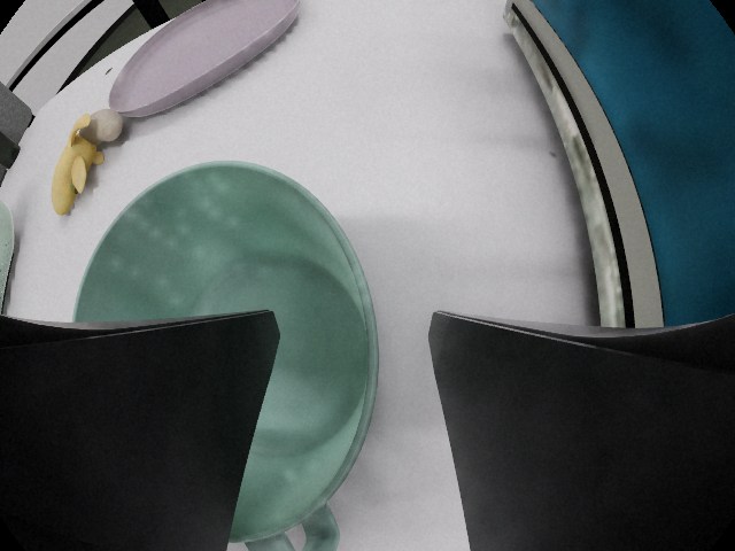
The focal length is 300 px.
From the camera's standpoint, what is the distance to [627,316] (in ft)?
0.337

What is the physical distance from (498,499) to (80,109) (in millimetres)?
641

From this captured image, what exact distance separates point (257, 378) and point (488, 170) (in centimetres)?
16.8

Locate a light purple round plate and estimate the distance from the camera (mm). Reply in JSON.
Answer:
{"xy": [211, 36], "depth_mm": 255}

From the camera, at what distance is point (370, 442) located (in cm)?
13.6

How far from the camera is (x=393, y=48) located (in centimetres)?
21.0

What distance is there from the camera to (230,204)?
11.3cm

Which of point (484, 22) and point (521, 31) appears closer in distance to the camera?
point (521, 31)

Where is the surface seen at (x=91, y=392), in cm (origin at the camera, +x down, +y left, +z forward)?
(1.3, 3.0, 2.2)

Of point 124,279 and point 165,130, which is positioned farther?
point 165,130

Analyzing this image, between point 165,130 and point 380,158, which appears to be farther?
point 165,130

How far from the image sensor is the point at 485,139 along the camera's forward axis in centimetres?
17.5

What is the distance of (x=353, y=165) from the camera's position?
0.178 metres

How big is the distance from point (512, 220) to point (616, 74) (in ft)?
0.342

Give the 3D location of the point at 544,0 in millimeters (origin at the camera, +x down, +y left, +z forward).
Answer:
(-195, -126, 124)

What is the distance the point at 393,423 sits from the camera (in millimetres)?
137

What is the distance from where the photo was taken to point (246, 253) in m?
0.154

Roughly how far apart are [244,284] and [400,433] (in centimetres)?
11.6
